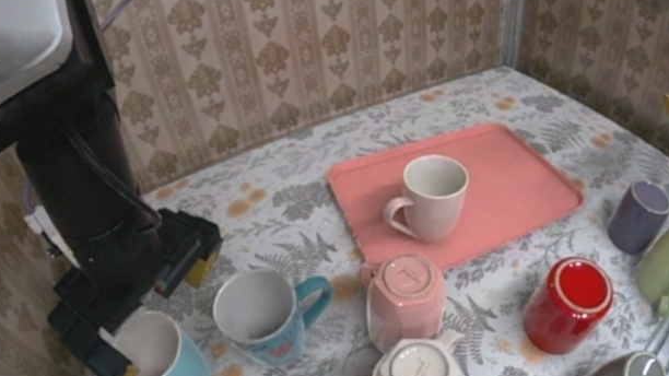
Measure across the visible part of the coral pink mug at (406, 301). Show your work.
Actual size: about 7.8 cm
Edges: (367, 309), (447, 293)
Size in pixels = sqrt((447 - 367)^2 + (309 - 293)^2) = 82 px
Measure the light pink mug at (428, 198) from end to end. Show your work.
Actual size: about 11.2 cm
Edges: (411, 234), (449, 158)
Size in pixels = sqrt((449 - 411)^2 + (234 - 158)^2) = 85 px
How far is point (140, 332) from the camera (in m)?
0.30
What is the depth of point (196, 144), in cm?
66.5
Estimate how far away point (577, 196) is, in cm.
49.8
